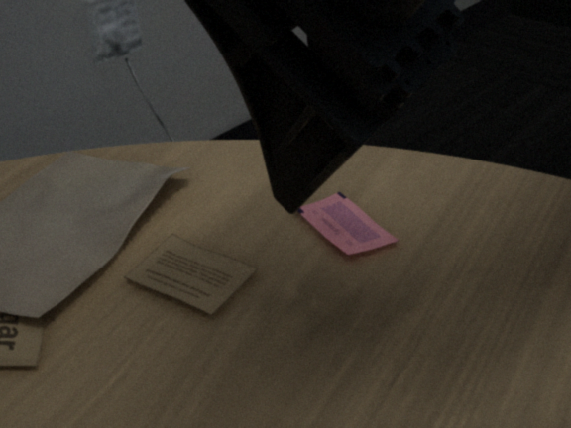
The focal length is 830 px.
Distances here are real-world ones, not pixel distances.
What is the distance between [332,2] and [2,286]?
25.2cm

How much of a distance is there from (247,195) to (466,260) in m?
0.147

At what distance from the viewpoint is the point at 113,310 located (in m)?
0.442

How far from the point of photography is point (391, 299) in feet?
1.452

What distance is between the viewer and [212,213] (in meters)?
0.518

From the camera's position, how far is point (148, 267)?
468mm

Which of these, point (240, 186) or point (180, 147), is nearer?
point (240, 186)

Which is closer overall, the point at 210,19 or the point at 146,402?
the point at 210,19

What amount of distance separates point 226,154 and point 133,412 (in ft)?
0.792

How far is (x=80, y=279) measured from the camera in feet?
1.490

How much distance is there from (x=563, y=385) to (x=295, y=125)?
17.7 centimetres

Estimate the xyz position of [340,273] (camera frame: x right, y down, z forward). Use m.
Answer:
(0.031, 0.033, 0.463)

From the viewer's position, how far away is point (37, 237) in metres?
0.497

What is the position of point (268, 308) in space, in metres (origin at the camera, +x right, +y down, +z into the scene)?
(-0.009, 0.050, 0.440)

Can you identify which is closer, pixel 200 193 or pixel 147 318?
pixel 147 318

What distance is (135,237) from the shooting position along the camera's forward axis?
499 mm

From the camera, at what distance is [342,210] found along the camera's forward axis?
20.05 inches
